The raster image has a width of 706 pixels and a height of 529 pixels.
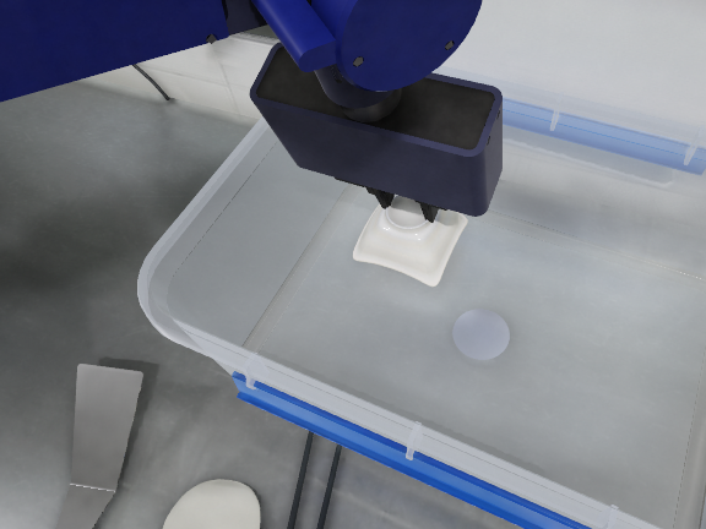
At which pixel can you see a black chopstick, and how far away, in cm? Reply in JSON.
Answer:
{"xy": [305, 463], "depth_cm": 42.8}

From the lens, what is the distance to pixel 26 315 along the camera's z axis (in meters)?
0.541

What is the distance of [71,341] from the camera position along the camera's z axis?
51.9 centimetres

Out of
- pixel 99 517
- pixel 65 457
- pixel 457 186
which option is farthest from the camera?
pixel 65 457

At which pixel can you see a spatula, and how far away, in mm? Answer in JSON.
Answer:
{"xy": [112, 416], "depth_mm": 443}

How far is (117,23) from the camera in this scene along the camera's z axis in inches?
6.83

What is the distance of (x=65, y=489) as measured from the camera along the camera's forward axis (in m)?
0.447

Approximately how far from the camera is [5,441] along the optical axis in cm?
47.4

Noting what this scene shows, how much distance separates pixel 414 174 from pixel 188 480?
28.4 cm

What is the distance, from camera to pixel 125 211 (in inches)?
23.55

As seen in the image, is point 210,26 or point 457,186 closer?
point 210,26

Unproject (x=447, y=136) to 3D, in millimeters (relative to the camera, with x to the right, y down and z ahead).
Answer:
(53, -71, 312)

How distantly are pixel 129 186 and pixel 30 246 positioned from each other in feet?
0.356

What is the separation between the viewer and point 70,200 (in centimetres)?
61.6

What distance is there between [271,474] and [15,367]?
24.9 centimetres

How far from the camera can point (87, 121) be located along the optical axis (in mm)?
683

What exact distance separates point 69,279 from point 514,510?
45.1cm

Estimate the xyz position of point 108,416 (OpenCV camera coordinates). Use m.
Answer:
(-0.181, 0.114, 0.443)

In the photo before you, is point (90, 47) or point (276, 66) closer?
point (90, 47)
